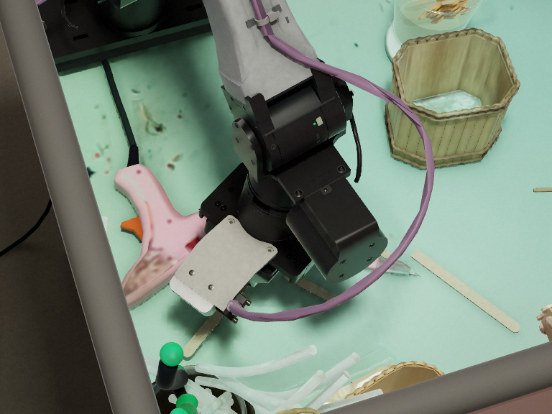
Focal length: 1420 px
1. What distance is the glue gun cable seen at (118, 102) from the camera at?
1.3 m.
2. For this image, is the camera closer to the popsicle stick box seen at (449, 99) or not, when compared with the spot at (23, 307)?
Yes.
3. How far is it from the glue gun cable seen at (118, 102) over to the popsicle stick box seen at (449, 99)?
0.3 m.
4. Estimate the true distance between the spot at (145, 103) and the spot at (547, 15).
0.4 m.
